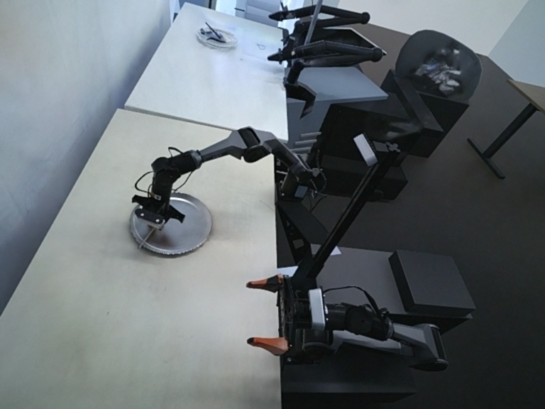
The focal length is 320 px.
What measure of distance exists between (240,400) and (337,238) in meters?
0.507

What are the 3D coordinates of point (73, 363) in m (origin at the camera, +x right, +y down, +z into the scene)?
(-0.462, 0.370, 0.746)

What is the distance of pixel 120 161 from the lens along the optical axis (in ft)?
3.916

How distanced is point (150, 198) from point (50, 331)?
0.403 m

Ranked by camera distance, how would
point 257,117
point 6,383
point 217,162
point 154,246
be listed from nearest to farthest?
point 6,383
point 154,246
point 217,162
point 257,117

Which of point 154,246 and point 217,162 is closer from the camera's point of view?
point 154,246

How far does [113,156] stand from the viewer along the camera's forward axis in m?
1.201

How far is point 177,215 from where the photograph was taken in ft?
3.204

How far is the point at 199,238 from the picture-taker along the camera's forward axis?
1055mm

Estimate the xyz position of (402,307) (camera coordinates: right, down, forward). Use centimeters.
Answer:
(47.7, 37.8, 118.3)

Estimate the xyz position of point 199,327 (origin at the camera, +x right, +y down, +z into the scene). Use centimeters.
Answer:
(-19.9, 33.3, 87.0)

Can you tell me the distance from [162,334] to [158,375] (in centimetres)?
9.8

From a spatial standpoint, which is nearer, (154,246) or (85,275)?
(85,275)

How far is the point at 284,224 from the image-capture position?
1.287 meters

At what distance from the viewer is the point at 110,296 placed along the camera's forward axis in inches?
34.10

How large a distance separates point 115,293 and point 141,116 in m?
0.829

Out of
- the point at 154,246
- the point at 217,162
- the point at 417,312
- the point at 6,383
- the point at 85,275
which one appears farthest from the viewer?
the point at 217,162

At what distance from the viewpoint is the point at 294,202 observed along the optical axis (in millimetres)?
1251

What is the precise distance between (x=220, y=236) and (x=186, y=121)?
2.101ft

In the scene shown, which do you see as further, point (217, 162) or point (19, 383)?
point (217, 162)

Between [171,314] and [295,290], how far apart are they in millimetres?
633

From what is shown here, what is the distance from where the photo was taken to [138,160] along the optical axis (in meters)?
1.219

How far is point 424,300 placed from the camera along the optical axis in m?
1.146
